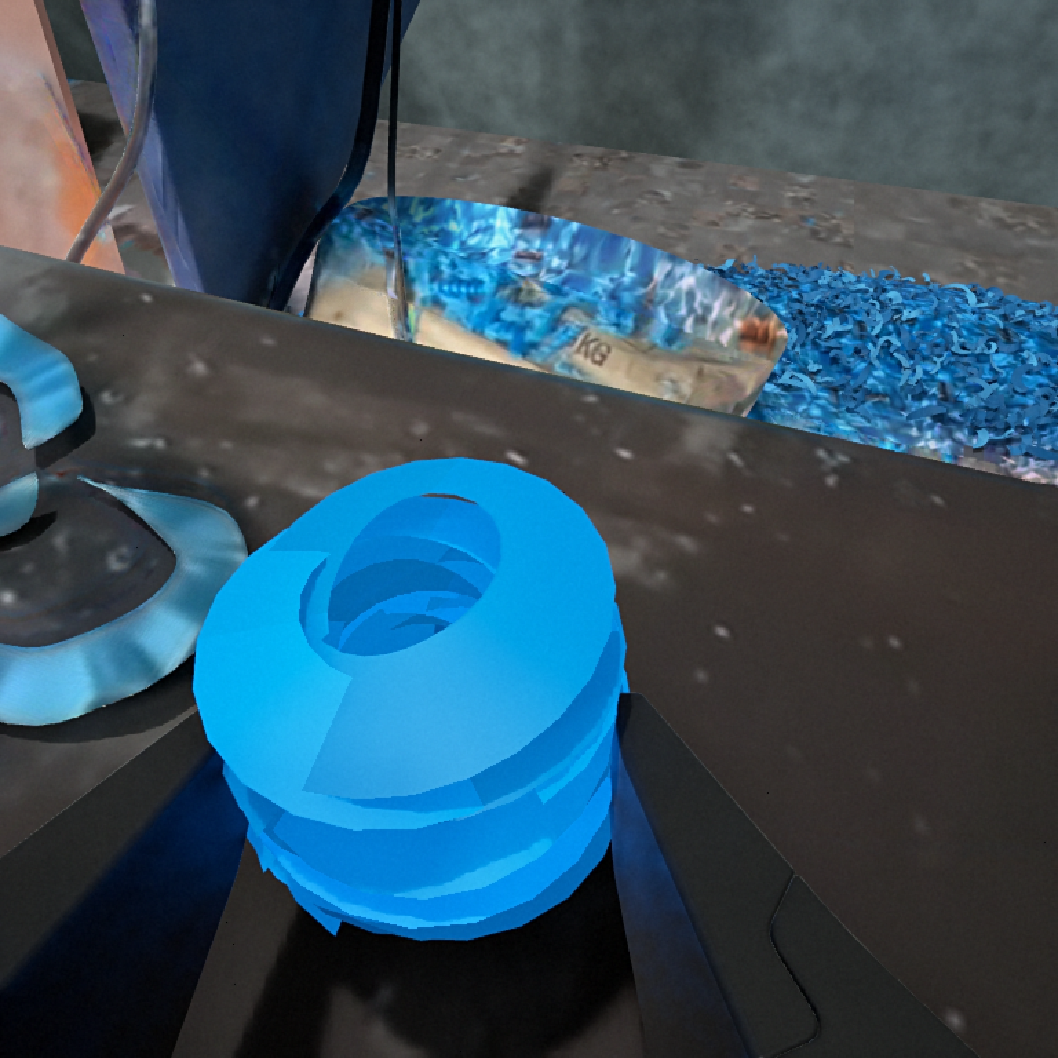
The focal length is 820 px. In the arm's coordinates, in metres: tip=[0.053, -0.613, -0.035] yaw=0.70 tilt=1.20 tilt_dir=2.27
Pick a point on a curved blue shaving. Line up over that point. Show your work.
Curved blue shaving: pixel (210, 550)
Going straight down, the gripper lands at: (442, 827)
Gap right in the image ~ -0.049 m
Gap up in the image ~ 0.053 m
Image right, in the arm's axes = (cos(yaw), sin(yaw)) = (cos(0.70), sin(0.70)) = (0.765, 0.644)
Image up, in the arm's axes = (-sin(yaw), cos(yaw)) = (-0.644, 0.765)
Move = gap right * image right + gap up * image up = -0.049 * (0.765, 0.644) + 0.053 * (-0.644, 0.765) = (-0.072, 0.009) m
Goal = tip + move = (0.053, -0.613) + (-0.072, 0.009) = (-0.019, -0.604) m
Distance to move = sqrt((-0.072)**2 + 0.009**2) = 0.073 m
Already lined up (within 0.02 m)? 0.073 >= 0.02, so no
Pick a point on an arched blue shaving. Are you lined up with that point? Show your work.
Arched blue shaving: pixel (57, 400)
Going straight down, the gripper lands at: (442, 827)
Gap right in the image ~ -0.093 m
Gap up in the image ~ 0.094 m
Image right, in the arm's axes = (cos(yaw), sin(yaw)) = (cos(0.70), sin(0.70)) = (0.765, 0.644)
Image up, in the arm's axes = (-sin(yaw), cos(yaw)) = (-0.644, 0.765)
Move = gap right * image right + gap up * image up = -0.093 * (0.765, 0.644) + 0.094 * (-0.644, 0.765) = (-0.132, 0.012) m
Goal = tip + move = (0.053, -0.613) + (-0.132, 0.012) = (-0.079, -0.601) m
Distance to move = sqrt((-0.132)**2 + 0.012**2) = 0.133 m
Lined up (within 0.02 m)? 0.133 >= 0.02, so no
